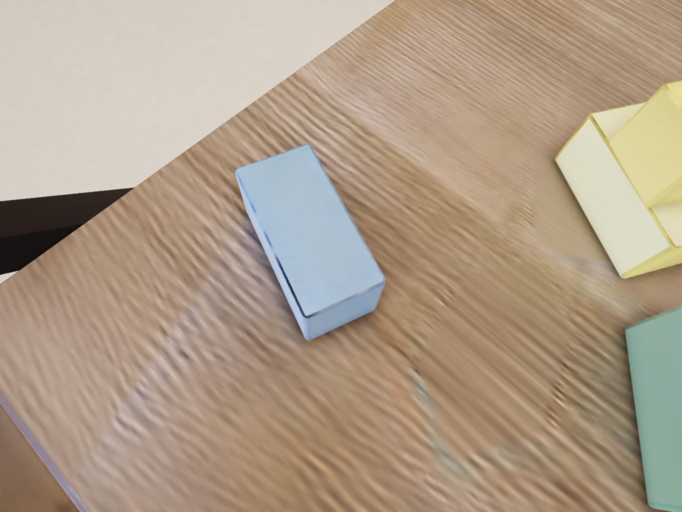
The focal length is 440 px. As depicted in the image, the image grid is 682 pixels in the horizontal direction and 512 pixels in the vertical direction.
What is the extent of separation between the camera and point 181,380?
6.01 inches

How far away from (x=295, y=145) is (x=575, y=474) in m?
0.16

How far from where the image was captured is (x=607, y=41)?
23.0cm

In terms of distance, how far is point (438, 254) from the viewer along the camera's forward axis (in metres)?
0.18

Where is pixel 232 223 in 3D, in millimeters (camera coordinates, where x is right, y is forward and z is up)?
(-44, 178, 13)

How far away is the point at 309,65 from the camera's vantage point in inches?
8.44

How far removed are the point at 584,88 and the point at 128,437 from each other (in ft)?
0.81

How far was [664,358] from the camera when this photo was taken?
0.14 metres

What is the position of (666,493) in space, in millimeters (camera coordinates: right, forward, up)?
(100, 136, -73)

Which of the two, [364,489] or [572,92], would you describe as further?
[572,92]

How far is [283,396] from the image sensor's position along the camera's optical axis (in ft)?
0.50

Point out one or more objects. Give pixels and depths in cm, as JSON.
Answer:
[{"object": "blue block", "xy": [325, 285], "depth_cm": 13.8}]

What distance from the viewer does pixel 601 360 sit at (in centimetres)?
16.2

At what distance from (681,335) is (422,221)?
9.4 centimetres

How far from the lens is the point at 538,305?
169 mm

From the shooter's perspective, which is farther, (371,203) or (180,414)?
(371,203)

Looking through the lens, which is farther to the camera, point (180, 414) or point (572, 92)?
point (572, 92)

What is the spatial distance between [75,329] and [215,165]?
8.3 cm
